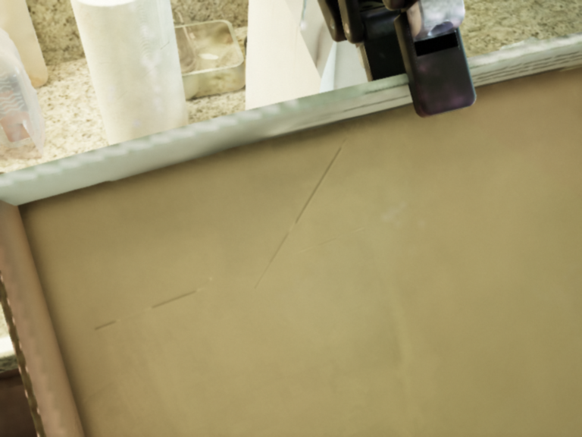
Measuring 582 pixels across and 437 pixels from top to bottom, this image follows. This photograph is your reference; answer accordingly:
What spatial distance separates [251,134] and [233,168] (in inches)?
0.82

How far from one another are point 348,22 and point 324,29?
26.81 inches

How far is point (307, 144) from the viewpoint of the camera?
28.9 cm

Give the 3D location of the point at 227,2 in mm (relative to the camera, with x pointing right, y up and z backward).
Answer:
(-116, 396, -1314)

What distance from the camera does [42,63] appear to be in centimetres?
122.1

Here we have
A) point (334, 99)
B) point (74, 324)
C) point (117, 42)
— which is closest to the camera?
point (334, 99)

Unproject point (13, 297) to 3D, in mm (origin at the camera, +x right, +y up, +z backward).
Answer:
(-92, -26, -237)

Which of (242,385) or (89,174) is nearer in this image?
(89,174)

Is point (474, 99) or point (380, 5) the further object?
point (380, 5)

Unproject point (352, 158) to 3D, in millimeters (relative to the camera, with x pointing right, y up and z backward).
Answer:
(25, 25, -293)

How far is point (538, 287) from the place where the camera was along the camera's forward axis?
0.310 m

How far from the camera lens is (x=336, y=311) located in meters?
0.293

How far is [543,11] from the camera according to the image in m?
1.171

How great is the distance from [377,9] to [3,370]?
78.0 cm

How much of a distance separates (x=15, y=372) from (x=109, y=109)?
1.281 ft

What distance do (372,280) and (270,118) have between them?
0.085 m

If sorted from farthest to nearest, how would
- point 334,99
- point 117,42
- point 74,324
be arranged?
1. point 117,42
2. point 74,324
3. point 334,99

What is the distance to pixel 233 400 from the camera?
0.286 m

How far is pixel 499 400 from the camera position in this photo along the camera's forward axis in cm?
30.7

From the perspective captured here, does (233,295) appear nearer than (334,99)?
No

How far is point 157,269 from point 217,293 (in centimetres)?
2.5

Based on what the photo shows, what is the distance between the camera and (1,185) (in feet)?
0.767

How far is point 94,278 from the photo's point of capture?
27.5cm
